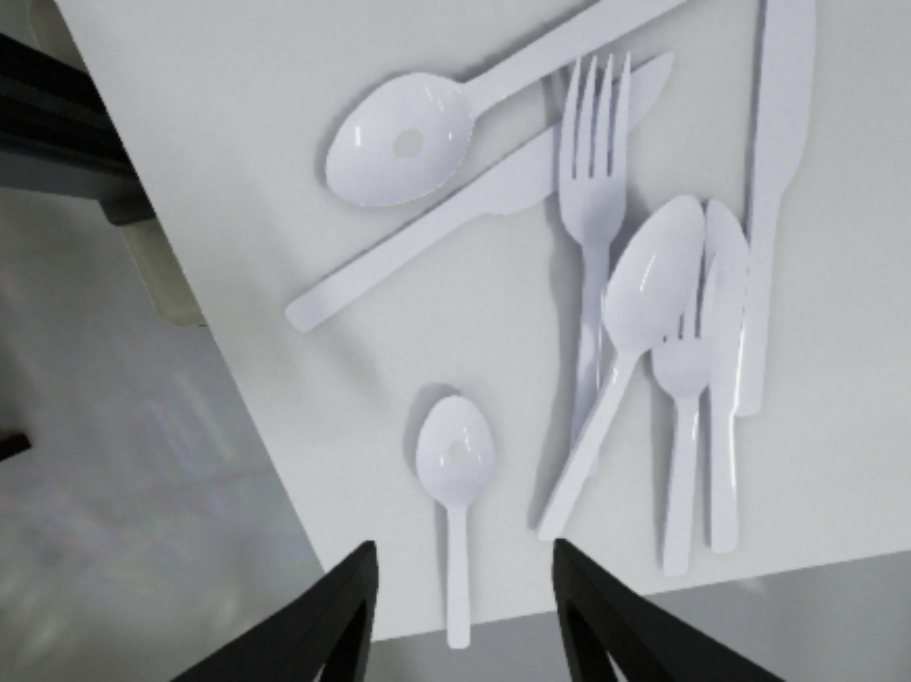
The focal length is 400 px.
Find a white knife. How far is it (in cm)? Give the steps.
Pixel: (722, 520)
Edge pixels: (726, 207), (726, 551)
Apparent span = 551 - 207 = 344 px
Real span ≈ 15.3 cm
Depth = focal length × real span / apparent span = 400 × 15.3 / 344 = 17.8 cm
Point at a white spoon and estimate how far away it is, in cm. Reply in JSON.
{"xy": [439, 423], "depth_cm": 17.2}
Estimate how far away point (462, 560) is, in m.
0.192
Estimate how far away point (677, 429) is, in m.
0.165
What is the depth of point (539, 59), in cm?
12.3
